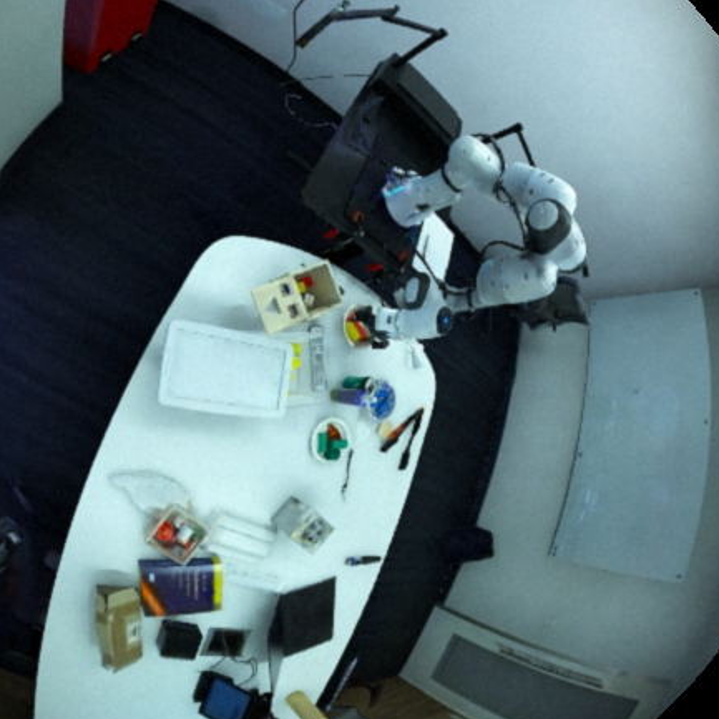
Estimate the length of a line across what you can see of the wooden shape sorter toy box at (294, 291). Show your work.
True span ≈ 14.1 cm
Edge pixels: (287, 272), (307, 321)
Apparent span = √((307 − 287)² + (321 − 272)²) = 53 px
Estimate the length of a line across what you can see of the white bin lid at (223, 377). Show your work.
True span ≈ 20.1 cm
Edge pixels: (218, 413), (232, 329)
Apparent span = √((232 − 218)² + (413 − 329)²) = 85 px
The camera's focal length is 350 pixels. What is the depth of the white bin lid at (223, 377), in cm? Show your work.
Depth = focal length × true span ÷ apparent span = 350 × 20.1 ÷ 85 = 82.8 cm
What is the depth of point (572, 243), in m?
0.55
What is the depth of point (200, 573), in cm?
79.7
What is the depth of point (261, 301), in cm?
86.5
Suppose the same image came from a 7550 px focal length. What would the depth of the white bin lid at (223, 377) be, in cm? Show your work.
Depth = focal length × true span ÷ apparent span = 7550 × 20.1 ÷ 85 = 1785.4 cm
